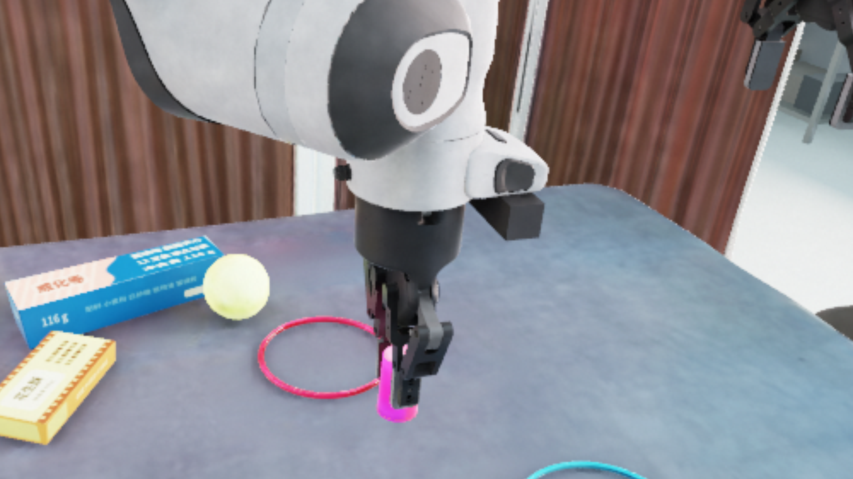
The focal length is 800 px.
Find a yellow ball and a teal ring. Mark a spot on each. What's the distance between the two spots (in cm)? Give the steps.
Yellow ball: pixel (224, 287), depth ≈ 77.9 cm
Teal ring: pixel (565, 464), depth ≈ 66.6 cm
Offset in the image plane ≈ 34.5 cm
Depth offset = 77.9 − 66.6 = 11.3 cm
Straight-line distance = √(offset in the image plane² + depth offset²) = √(34.5² + 11.3²) = 36.3 cm
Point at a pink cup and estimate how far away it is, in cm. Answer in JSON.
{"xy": [393, 416], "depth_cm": 62.4}
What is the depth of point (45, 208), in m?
1.26
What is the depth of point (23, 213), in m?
1.26
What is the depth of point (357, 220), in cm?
53.7
